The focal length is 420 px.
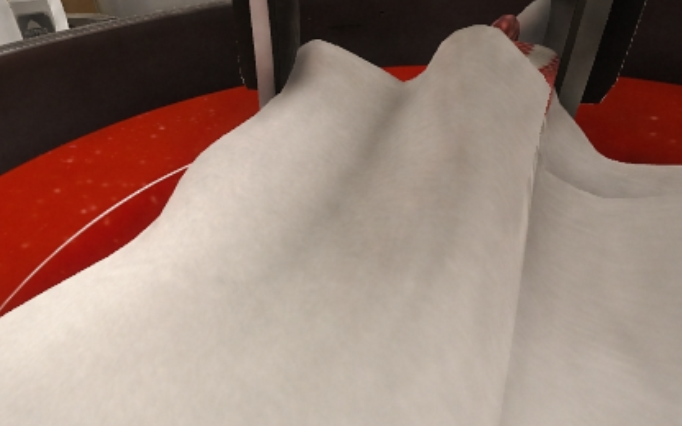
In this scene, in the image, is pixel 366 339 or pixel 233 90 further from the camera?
pixel 233 90

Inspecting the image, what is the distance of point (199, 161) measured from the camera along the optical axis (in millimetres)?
99

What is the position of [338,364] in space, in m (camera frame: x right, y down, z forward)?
(-0.001, 0.019, 0.055)

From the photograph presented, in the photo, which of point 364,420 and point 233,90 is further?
point 233,90

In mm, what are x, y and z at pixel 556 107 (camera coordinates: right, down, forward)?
(47, -24, 102)

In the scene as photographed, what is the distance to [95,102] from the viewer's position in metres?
0.152

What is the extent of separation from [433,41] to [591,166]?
0.117 m

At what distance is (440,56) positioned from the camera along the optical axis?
91 mm

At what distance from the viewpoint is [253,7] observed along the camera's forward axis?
10.4 cm

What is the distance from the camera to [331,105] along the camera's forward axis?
0.104 meters

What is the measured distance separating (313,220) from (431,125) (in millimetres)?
29

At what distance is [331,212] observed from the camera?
88mm

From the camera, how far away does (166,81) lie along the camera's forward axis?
0.170 m

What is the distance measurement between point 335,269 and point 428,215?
0.017 m

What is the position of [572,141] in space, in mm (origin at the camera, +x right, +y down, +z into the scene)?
(50, -16, 101)

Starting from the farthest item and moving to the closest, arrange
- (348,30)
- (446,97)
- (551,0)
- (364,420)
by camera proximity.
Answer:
(348,30), (551,0), (446,97), (364,420)

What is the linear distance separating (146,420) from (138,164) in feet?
0.325

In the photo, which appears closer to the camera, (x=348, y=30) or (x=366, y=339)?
(x=366, y=339)

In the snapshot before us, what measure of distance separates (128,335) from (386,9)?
0.175 metres

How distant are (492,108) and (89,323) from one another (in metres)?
0.076

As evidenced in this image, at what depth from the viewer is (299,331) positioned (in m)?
0.062

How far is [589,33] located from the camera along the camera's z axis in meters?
0.096

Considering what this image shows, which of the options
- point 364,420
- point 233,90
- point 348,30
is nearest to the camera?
point 364,420
